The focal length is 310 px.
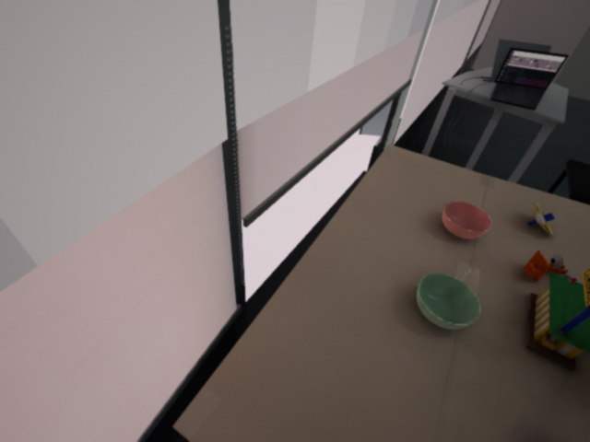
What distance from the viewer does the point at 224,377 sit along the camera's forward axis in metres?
0.579

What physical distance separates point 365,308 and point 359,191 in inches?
17.32

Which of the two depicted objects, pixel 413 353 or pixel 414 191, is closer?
pixel 413 353

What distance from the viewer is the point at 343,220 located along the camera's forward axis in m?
0.921

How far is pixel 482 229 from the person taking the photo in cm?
90.0

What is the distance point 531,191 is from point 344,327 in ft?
3.006

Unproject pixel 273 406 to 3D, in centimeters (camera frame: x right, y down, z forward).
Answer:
(-3.8, 32.6, 54.9)

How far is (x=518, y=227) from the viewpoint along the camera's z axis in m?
0.959

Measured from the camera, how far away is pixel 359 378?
595mm

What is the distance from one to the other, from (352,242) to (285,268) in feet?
2.377

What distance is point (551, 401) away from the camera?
593mm

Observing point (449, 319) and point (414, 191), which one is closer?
point (449, 319)

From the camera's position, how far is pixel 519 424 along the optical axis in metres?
0.560

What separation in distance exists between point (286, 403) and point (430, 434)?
25.2cm

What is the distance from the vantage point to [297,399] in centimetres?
56.1

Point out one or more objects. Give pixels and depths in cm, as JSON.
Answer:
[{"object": "pink bowl", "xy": [467, 215], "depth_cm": 94.6}, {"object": "pole", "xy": [565, 330], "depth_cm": 59.9}, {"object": "green bowl", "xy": [435, 291], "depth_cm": 74.2}]

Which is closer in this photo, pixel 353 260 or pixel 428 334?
pixel 428 334

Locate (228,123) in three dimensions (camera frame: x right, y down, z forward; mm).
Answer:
(-132, -192, 617)
